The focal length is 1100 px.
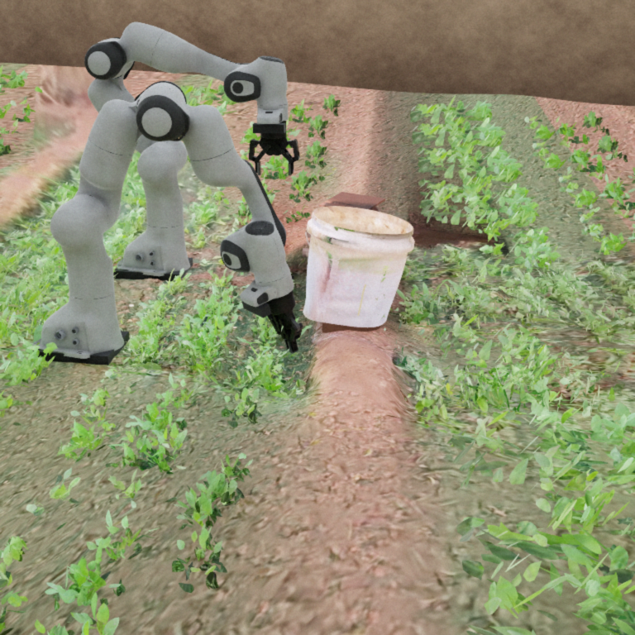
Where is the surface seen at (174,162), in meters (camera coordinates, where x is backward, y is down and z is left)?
(-3.209, -0.452, 0.416)

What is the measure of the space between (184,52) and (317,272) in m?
0.85

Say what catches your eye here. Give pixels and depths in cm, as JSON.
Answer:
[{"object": "white plastic bucket", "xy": [372, 250], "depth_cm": 264.3}]

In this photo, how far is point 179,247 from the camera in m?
3.33

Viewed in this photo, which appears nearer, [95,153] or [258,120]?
[95,153]

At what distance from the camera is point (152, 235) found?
3.31 meters

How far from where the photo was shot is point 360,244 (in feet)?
8.64

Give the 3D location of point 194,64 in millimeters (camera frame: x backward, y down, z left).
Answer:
(-3199, -734, 357)

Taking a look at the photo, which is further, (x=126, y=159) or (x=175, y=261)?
(x=175, y=261)

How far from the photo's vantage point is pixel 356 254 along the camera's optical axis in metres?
2.66

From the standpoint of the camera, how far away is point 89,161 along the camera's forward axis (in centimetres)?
255.6

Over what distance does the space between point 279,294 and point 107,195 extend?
1.557ft

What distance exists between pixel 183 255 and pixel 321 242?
2.547 ft

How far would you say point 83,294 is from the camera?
267.5cm

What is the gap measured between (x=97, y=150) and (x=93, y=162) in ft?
0.10

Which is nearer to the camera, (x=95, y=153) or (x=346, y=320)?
(x=95, y=153)

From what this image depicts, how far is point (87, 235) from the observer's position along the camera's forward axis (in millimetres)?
2560

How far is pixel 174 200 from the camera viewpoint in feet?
10.73
